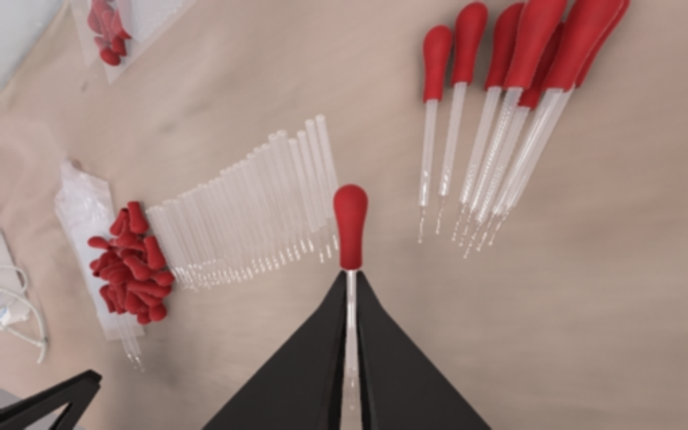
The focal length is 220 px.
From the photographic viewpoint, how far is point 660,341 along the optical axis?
0.346 feet

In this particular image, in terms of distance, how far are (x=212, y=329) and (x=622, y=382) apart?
1.015ft

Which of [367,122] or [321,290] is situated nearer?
[367,122]

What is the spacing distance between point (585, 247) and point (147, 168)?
0.37 m

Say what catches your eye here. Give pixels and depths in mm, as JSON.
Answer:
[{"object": "glass tube", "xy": [250, 214], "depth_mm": 182}, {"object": "dropper", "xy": [538, 11], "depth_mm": 89}]

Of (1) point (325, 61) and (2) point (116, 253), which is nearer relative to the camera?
(1) point (325, 61)

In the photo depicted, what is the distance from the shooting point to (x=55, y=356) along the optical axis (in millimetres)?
405

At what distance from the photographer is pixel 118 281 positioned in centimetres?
22.5

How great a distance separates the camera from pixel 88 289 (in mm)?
320

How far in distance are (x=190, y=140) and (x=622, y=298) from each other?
0.33 m

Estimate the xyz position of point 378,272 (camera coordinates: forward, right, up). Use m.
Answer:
(0.154, 0.025, -0.041)

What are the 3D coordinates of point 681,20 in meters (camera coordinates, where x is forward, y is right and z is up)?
(0.092, 0.145, 0.083)

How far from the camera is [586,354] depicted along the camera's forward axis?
0.12 metres

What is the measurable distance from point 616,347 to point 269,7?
30.5cm

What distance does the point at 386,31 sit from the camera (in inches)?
5.33

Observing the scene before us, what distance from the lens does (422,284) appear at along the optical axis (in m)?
0.14

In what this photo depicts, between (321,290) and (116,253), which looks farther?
(116,253)

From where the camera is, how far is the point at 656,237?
4.02 inches
